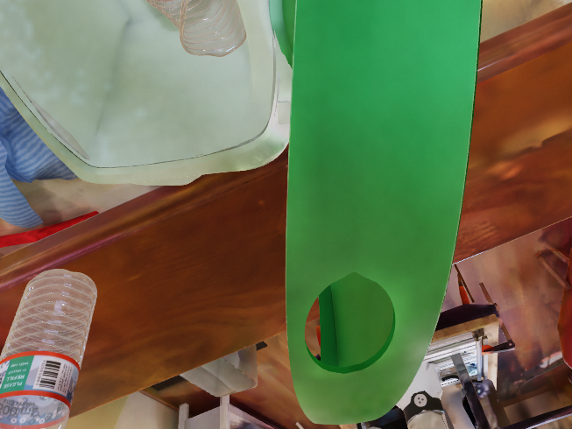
Input: Depth-wise, the clear water bottle at 45,317 or the red long stick at 24,239: which comes first?
Output: the clear water bottle
Input: Compute the depth difference, the point at 199,205 minus the point at 315,195.
Output: about 37.9 centimetres
Input: Does the point at 363,40 or the point at 516,105 sit farther from the camera?
Output: the point at 516,105
Input: In this picture, how far from the camera is the point at 322,189?
Output: about 8.6 centimetres
Input: depth from camera for the point at 205,186
Output: about 46.1 centimetres
Input: is the camera less than 30 centimetres away from the point at 30,272
Output: no
Input: How far would I have to move to get from the clear water bottle at 45,317 to the point at 315,195 in a straight line?
Output: about 44.2 centimetres
